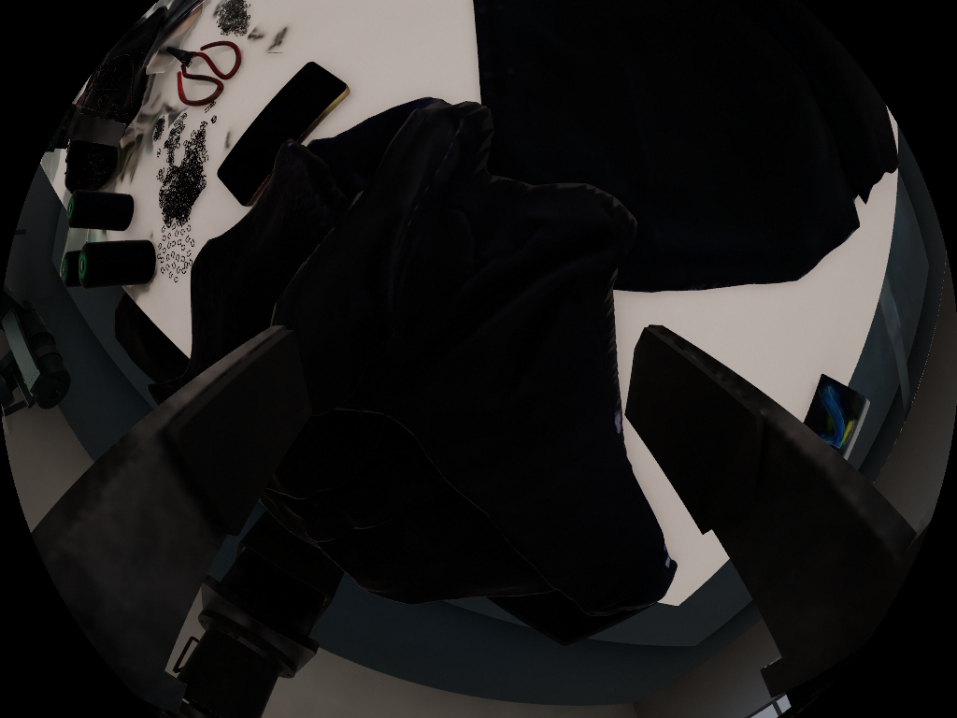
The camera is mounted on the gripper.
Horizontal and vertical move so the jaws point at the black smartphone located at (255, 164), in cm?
Aligning the claw with the black smartphone located at (255, 164) in the gripper frame takes 21.3cm to the left and 11.3cm up.
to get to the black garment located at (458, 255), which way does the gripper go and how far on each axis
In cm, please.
The gripper-frame move from the fingertips to the black garment located at (458, 255) is 0.5cm to the left, 1.1cm up and 13.2cm forward.
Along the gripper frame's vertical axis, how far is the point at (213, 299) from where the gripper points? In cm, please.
The up/down move of the end effector in its own frame that lines it up with the point at (213, 299) is 1.2cm down.
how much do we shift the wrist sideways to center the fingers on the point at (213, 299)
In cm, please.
The off-center distance of the point at (213, 299) from the gripper centerline is 23.1cm to the left.
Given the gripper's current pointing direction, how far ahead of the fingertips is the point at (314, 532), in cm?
Ignoring sideways offset, the point at (314, 532) is ahead of the fingertips along the gripper's pointing direction by 10.9cm.
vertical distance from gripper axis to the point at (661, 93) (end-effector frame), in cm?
According to the wrist camera, the point at (661, 93) sits relative to the claw's center line at 17.9cm up.
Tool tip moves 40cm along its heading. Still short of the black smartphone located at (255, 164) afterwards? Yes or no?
No.
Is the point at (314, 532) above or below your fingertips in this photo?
In the photo, the point at (314, 532) is below the fingertips.
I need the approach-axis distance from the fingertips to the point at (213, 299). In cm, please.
For the fingertips to be even with the point at (213, 299), the arm must advance 17.3cm.
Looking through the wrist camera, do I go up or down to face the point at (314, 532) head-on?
In the camera picture, the vertical way to aim at the point at (314, 532) is down.
